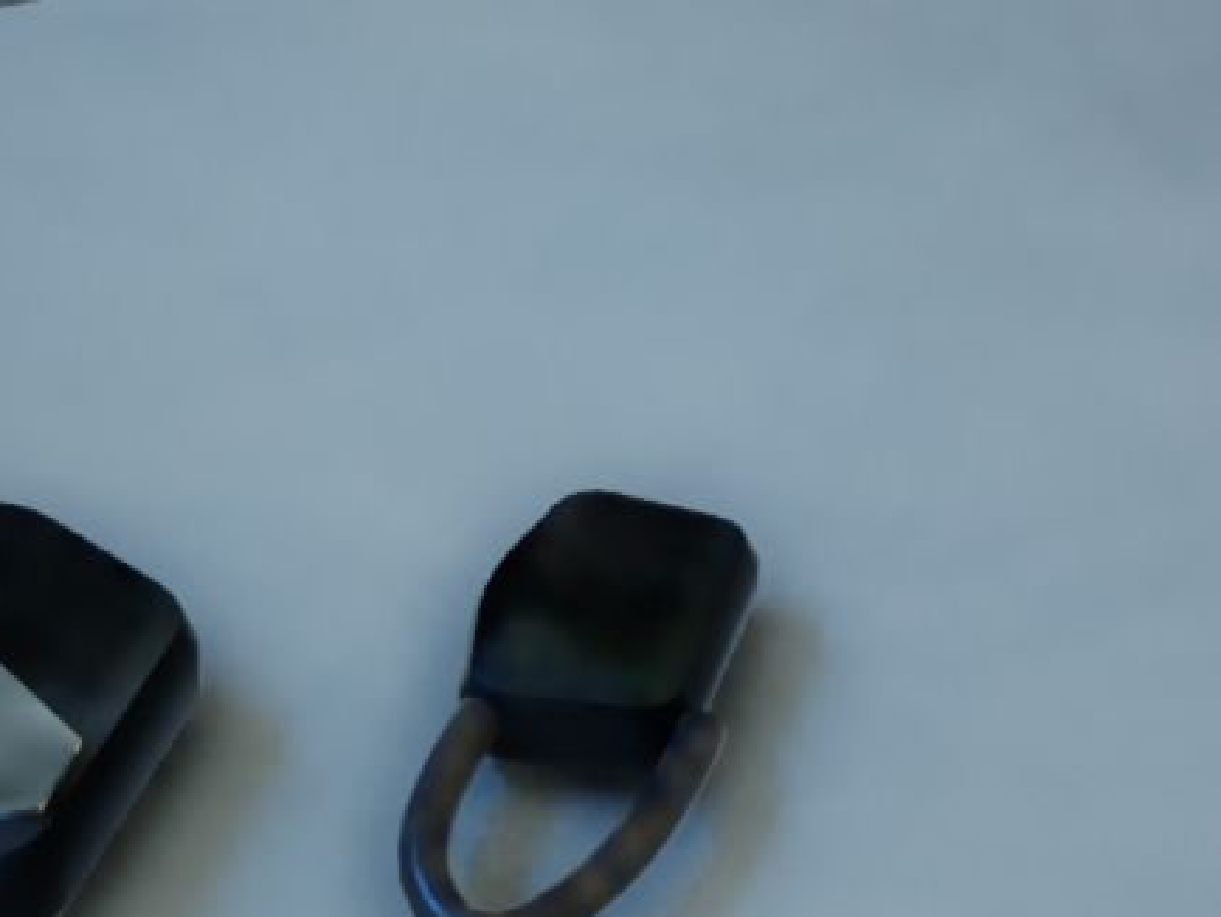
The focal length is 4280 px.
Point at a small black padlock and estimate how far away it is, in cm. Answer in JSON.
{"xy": [640, 611], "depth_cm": 35.5}
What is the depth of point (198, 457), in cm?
38.7
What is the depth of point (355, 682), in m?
0.364
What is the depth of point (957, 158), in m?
0.422
